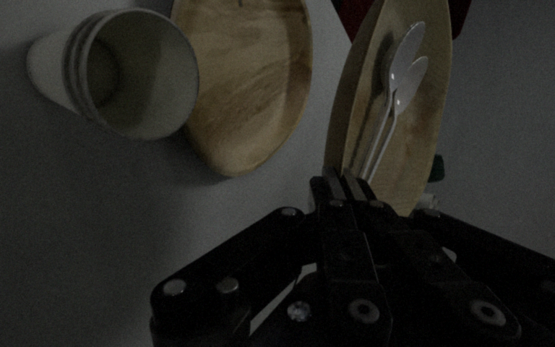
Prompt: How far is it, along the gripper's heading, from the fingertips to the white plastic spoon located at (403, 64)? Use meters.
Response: 0.116 m

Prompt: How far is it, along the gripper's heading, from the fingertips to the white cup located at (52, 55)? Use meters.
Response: 0.067 m

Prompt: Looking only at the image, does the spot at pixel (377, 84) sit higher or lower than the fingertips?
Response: higher

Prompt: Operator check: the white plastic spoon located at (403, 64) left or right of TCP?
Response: right

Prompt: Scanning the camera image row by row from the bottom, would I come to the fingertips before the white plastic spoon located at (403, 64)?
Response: yes

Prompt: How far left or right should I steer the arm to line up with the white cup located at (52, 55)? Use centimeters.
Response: left 16.5 cm

